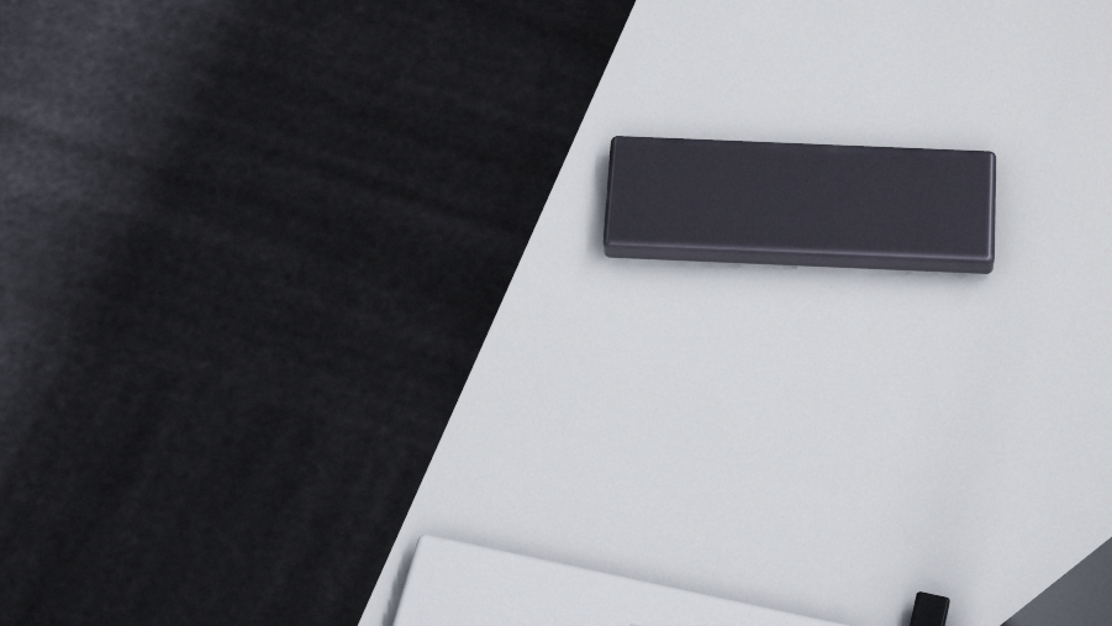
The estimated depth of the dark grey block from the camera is 1.44 metres.
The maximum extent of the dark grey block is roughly 0.16 metres.
